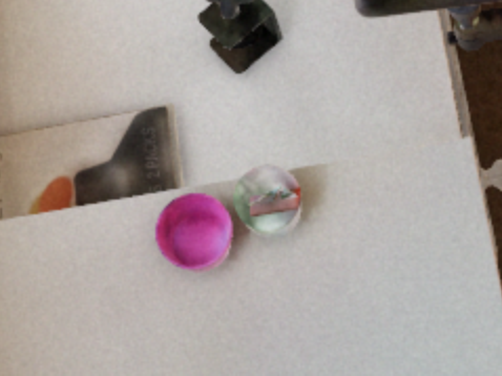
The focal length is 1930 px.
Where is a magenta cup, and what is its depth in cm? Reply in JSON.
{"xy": [185, 238], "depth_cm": 148.6}
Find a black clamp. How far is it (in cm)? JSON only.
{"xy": [246, 36], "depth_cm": 174.0}
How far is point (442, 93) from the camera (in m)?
1.742
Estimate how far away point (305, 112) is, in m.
1.750
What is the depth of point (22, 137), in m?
1.756
